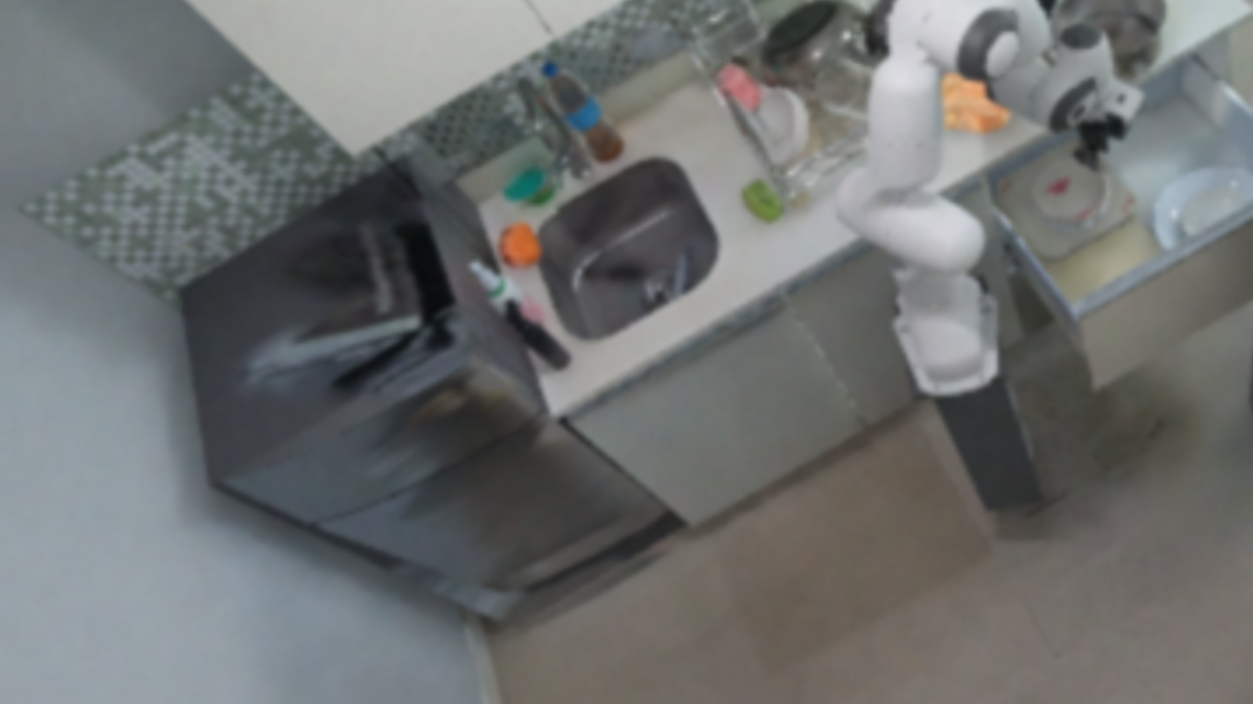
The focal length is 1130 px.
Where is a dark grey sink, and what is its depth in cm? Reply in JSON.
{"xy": [610, 225], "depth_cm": 257.6}
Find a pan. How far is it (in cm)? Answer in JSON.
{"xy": [806, 40], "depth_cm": 224.9}
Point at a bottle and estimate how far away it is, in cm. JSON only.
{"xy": [565, 96], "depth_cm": 229.9}
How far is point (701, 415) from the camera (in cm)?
246.3
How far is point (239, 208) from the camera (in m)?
2.298
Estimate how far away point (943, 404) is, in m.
2.191
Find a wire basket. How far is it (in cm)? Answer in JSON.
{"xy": [733, 8], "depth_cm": 221.5}
